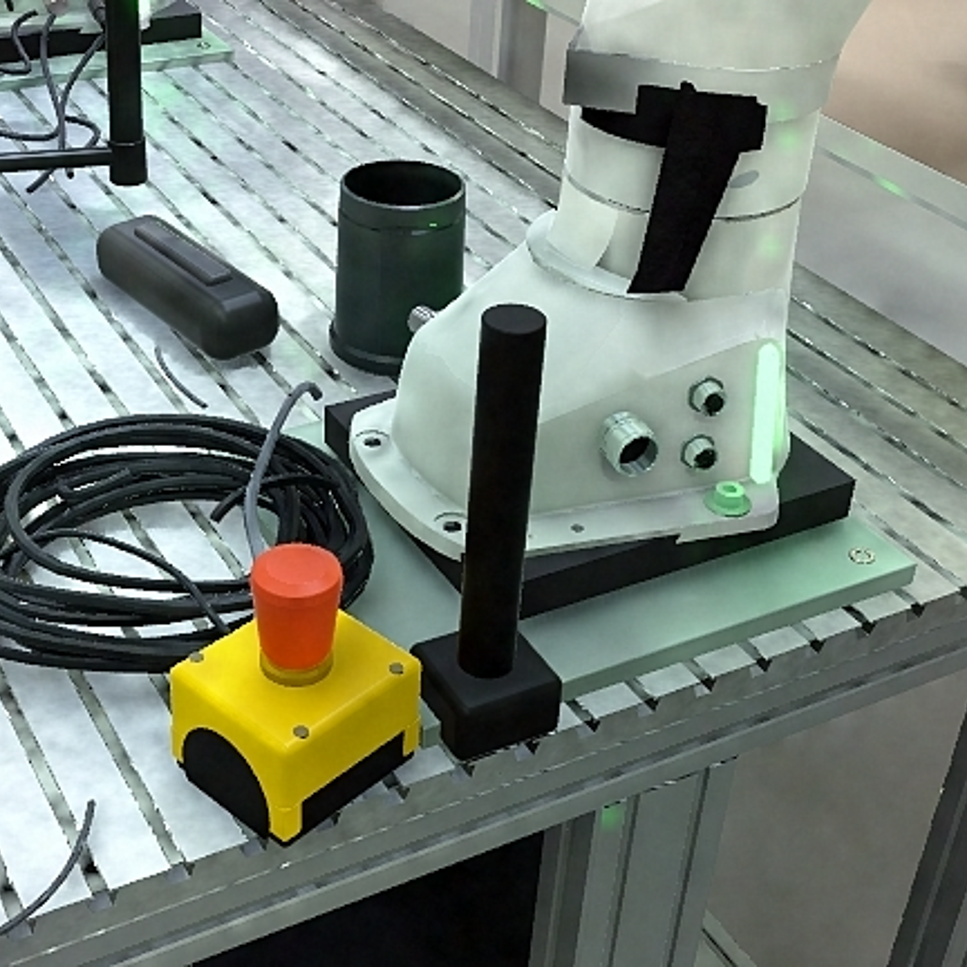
1. In this image, is the emergency stop button at (341, 692) narrower than 2 in?
no
2. Would you mind estimating how wide the black elongated box at (184, 283) is (inches)? A rough figure will do. Digits only.
2
3. Work out which of the emergency stop button at (341, 692) and the black elongated box at (184, 283) is closer to the camera.
emergency stop button
